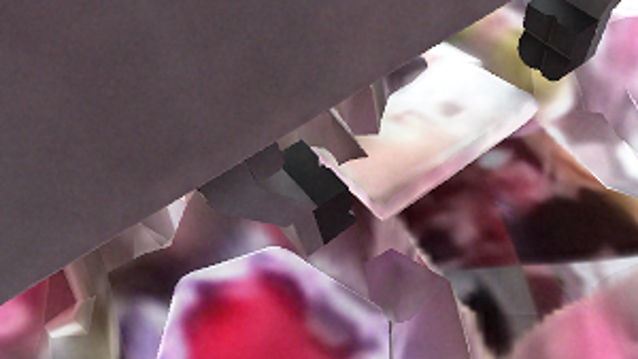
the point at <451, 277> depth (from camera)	107 millimeters
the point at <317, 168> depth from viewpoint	102 millimeters
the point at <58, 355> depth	127 millimeters
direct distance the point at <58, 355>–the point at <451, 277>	103 millimeters
